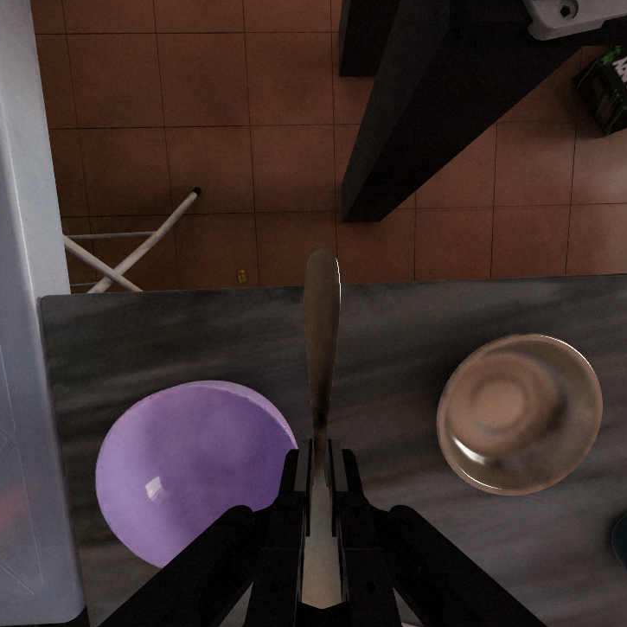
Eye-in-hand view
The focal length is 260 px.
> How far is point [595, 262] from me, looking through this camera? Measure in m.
0.995 m.
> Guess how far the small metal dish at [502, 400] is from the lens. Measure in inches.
10.1 in.
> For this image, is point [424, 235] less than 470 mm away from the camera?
Nope.
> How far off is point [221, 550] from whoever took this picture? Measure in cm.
8.6 cm.
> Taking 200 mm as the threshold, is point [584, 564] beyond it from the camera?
Yep.
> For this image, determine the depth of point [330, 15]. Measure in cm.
88.3 cm.
